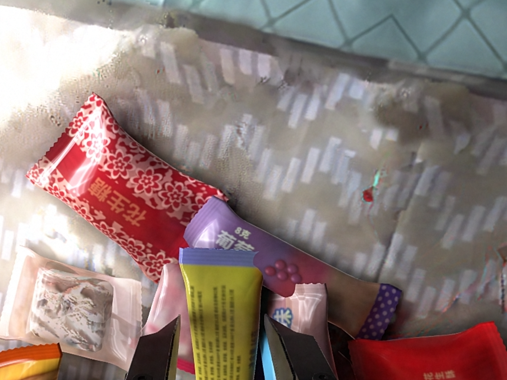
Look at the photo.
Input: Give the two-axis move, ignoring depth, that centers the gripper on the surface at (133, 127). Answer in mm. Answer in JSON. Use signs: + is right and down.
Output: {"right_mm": -40, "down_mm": -82}
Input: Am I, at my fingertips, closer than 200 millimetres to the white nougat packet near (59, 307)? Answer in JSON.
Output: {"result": true}
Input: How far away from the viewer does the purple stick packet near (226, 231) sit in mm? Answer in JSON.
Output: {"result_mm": 175}
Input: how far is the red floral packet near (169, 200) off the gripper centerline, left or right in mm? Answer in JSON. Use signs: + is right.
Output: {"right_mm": -23}
